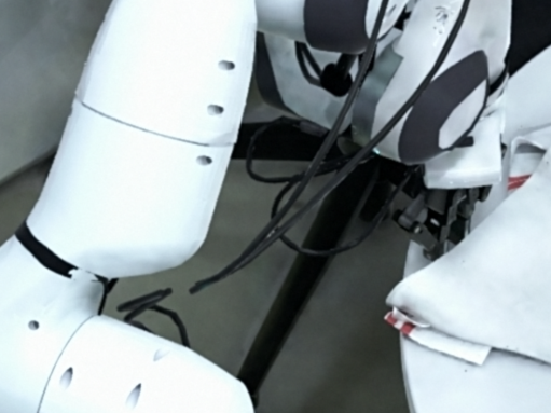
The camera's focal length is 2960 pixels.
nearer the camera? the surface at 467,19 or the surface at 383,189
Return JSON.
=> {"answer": "surface at 467,19"}
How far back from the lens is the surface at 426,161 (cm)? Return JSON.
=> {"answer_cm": 237}
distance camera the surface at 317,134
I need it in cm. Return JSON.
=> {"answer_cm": 250}
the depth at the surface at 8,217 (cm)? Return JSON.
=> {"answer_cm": 364}
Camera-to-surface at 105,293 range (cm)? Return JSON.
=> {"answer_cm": 197}
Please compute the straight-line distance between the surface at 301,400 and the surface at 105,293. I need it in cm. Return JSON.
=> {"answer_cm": 150}
